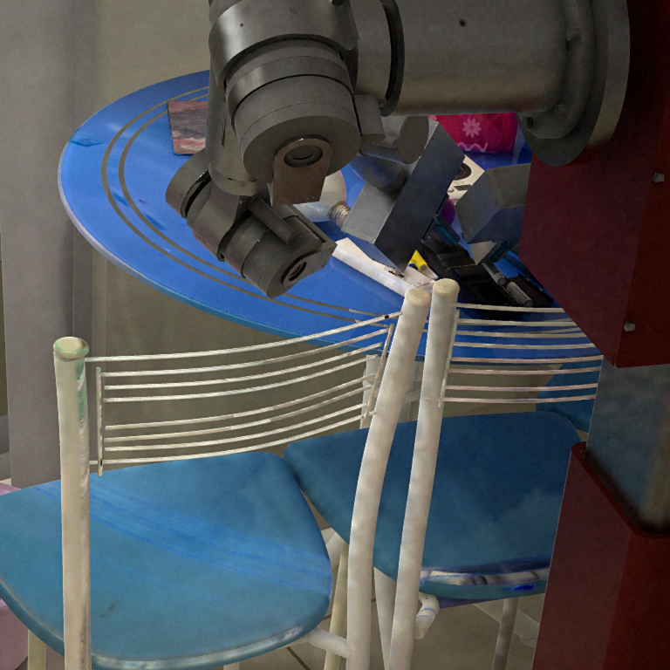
how far between the point at column 321, row 129 and the chair located at column 492, row 495
A: 103 centimeters
B: 59 centimeters
Answer: A
How distant is the point at column 569, row 50 from the point at column 72, row 260?
A: 96 centimeters
B: 61 centimeters
C: 150 centimeters
Answer: C
Which sits in front relative to the camera, the point at column 321, row 129 or the chair located at column 492, row 495?
A: the chair located at column 492, row 495
B: the point at column 321, row 129
Answer: B
What's the depth of the point at column 569, row 50 in this frame?
A: 237 centimeters
B: 102 centimeters
C: 155 centimeters
Answer: B
The point at column 315, row 242 and the point at column 45, row 222: which of them is farther from the lens?
A: the point at column 315, row 242
B: the point at column 45, row 222
Answer: B
What is the depth value of the point at column 461, row 550?
A: 182 centimeters
B: 334 centimeters
Answer: A
For this image, determine the depth of the point at column 72, row 260.
A: 146 centimeters
B: 241 centimeters
Answer: B
How far from the point at column 144, row 21 is the point at column 461, row 550?
A: 90 centimeters
B: 63 centimeters
Answer: A
